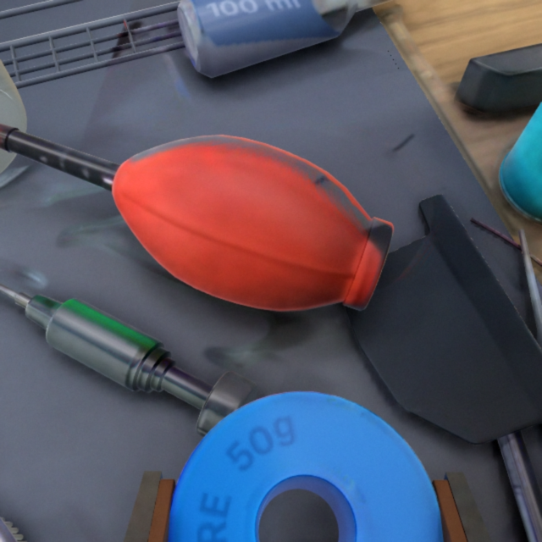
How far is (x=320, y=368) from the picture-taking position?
0.667 ft

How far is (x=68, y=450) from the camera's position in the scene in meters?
0.191

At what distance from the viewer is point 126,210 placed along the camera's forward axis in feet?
0.620

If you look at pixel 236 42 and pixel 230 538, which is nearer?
pixel 230 538

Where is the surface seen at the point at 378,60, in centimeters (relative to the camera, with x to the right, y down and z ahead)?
(5.1, -10.1, 26.8)

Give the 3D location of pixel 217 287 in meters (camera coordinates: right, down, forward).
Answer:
(-0.018, 0.005, 0.183)

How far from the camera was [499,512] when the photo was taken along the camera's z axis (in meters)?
0.183

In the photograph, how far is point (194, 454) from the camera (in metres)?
0.120

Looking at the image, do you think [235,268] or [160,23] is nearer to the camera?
[235,268]

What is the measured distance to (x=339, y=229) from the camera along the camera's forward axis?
6.88 inches

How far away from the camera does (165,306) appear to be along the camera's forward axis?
0.214m

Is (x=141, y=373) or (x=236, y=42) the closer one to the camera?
(x=141, y=373)

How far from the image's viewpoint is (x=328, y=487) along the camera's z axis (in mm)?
123

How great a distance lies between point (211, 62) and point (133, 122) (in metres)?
0.044

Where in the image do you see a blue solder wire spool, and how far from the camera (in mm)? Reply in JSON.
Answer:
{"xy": [298, 455], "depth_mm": 120}

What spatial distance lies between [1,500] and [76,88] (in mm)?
178

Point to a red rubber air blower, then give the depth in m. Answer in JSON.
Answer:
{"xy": [198, 223], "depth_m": 0.172}

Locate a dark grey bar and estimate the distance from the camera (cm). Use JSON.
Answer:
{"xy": [513, 79], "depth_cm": 23.7}

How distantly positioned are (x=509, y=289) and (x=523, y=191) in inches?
1.59

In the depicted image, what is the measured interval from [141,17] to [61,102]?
0.205 feet

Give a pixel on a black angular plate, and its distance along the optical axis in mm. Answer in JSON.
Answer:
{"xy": [433, 312], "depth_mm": 204}
